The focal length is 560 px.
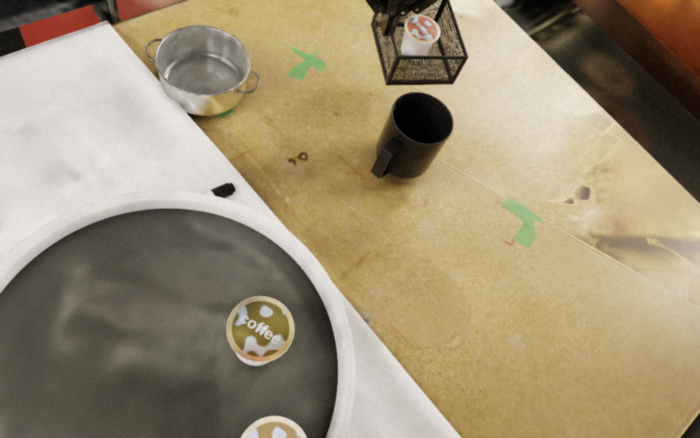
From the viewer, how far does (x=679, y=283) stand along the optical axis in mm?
809

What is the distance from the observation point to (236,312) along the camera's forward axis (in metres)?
0.42

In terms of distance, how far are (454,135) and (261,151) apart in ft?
0.96

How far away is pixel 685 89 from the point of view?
1849 mm

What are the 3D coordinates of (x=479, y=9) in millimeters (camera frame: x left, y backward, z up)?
(-229, -992, 369)

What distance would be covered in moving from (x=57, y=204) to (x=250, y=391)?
1.224 ft

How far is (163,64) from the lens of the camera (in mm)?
768

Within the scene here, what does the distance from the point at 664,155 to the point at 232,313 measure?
197.6 cm

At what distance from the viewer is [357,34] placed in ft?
2.95

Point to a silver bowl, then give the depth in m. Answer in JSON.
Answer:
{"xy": [217, 68], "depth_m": 0.803}

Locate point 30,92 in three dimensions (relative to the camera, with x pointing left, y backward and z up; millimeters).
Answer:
(408, -718, 161)

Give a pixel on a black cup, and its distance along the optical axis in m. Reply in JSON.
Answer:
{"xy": [431, 122], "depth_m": 0.760}

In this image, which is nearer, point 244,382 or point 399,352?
point 244,382

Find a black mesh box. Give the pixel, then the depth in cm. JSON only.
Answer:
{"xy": [449, 74], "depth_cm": 79.2}

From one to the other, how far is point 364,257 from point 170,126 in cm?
30.6

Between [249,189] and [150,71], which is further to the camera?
[150,71]

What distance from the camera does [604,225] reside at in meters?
0.83

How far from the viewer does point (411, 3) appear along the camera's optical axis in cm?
69.8

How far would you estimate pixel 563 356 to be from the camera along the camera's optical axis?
2.343 ft

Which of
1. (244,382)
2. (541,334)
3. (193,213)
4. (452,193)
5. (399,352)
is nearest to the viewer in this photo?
(244,382)

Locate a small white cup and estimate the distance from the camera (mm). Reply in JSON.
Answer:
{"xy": [256, 333], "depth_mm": 420}
